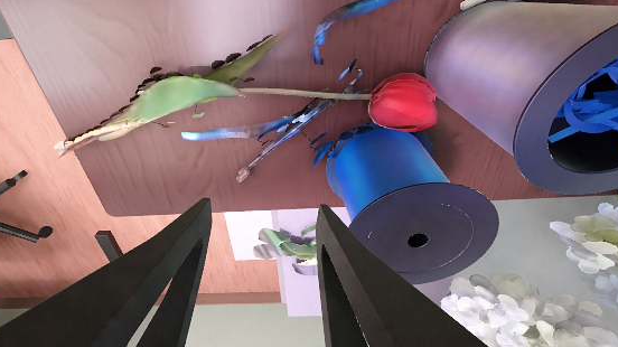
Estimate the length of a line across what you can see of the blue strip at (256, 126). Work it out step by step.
Real size: about 10.8 cm
Edges: (191, 140), (311, 115)
Size in the image = sqrt((311 - 191)^2 + (140 - 115)^2) = 123 px
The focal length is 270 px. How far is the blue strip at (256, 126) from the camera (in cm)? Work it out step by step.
Distance from the camera = focal length * real size / size in the image = 270 * 10.8 / 123 = 23.7 cm
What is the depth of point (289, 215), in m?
0.527
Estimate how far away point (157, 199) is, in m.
0.285
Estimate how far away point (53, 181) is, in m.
1.281
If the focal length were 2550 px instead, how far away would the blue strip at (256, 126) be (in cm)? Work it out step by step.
Distance from the camera = focal length * real size / size in the image = 2550 * 10.8 / 123 = 223.9 cm
